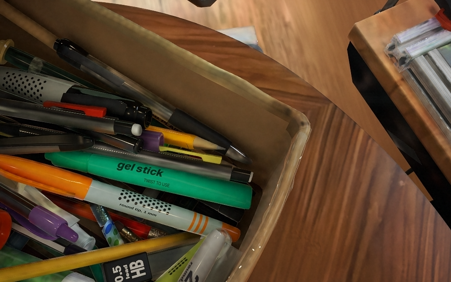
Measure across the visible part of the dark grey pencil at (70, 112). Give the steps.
Real size ≈ 1.2 cm
Opposite edges: (69, 126), (72, 104)
Size in the image = sqrt((72 - 69)^2 + (126 - 104)^2) = 22 px
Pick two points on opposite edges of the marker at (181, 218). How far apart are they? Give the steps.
Real size ≈ 8.6 cm
Opposite edges: (88, 189), (239, 236)
Size in the image = sqrt((239 - 88)^2 + (236 - 189)^2) = 158 px
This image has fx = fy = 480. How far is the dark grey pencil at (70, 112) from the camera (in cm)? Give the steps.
Distance from the camera = focal length * real size / size in the image = 480 * 1.2 / 22 = 26.2 cm
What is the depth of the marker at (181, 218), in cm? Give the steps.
Distance from the camera = focal length * real size / size in the image = 480 * 8.6 / 158 = 26.1 cm
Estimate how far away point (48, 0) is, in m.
0.252
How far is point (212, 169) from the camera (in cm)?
26.2
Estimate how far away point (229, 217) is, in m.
0.288
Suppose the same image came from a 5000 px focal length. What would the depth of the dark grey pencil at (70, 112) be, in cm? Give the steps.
Distance from the camera = focal length * real size / size in the image = 5000 * 1.2 / 22 = 272.7 cm
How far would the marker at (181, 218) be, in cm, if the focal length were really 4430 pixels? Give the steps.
Distance from the camera = focal length * real size / size in the image = 4430 * 8.6 / 158 = 241.1 cm
